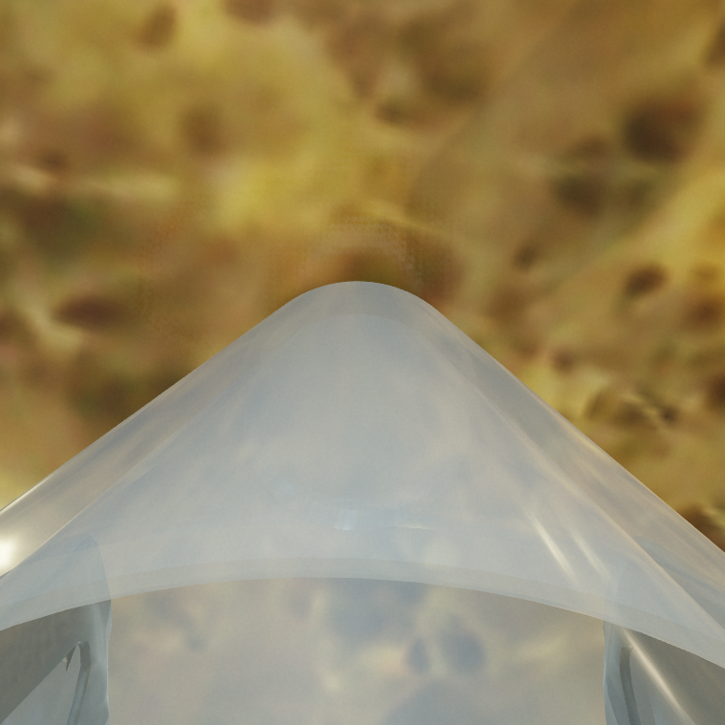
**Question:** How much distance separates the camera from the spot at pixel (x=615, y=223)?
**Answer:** From the lens, the spot at pixel (x=615, y=223) is about 216 millimeters away.

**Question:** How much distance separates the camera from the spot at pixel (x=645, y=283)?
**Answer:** From the lens, the spot at pixel (x=645, y=283) is about 220 millimeters away.

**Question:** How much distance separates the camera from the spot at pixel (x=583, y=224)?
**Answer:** From the lens, the spot at pixel (x=583, y=224) is about 216 millimeters away.

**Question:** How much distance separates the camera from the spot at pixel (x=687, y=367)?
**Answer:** From the lens, the spot at pixel (x=687, y=367) is about 226 millimeters away.

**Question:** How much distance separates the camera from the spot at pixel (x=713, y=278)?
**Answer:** From the lens, the spot at pixel (x=713, y=278) is about 220 millimeters away.

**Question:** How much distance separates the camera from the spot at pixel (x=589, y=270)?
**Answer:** From the lens, the spot at pixel (x=589, y=270) is about 219 millimeters away.

